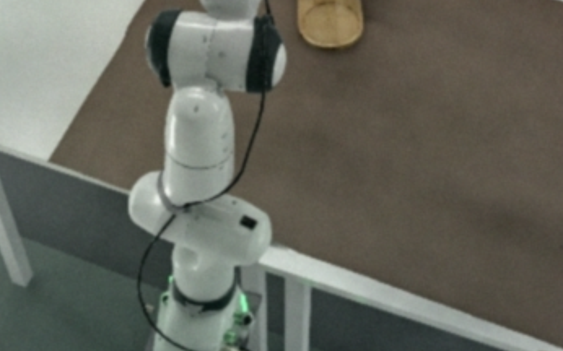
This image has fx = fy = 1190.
The 3D distance between pixel (269,332) and pixel (508,207) comes to 0.9 m.
The wooden rack located at (332,5) sits 2.6 m from the camera.
The z-distance from the camera to pixel (77,200) is 3.2 m.
Taking depth into account, the wooden rack located at (332,5) and pixel (300,225) are 0.6 m apart.
